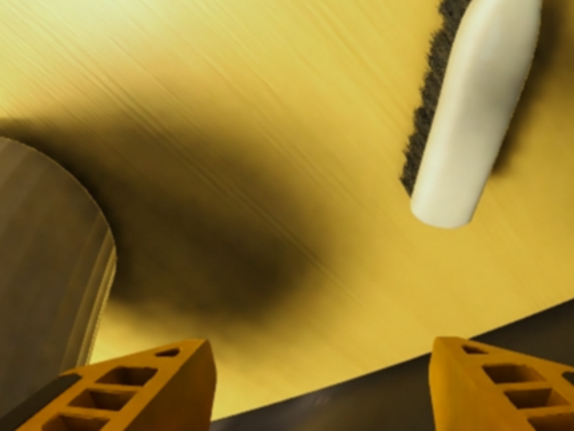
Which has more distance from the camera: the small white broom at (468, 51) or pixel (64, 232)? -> I'd go with pixel (64, 232).
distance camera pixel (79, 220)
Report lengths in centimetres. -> Around 31.0 centimetres.
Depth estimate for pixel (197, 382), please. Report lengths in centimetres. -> I'd say 10.3 centimetres.
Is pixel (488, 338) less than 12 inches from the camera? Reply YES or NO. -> NO
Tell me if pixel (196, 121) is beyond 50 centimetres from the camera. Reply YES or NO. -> NO
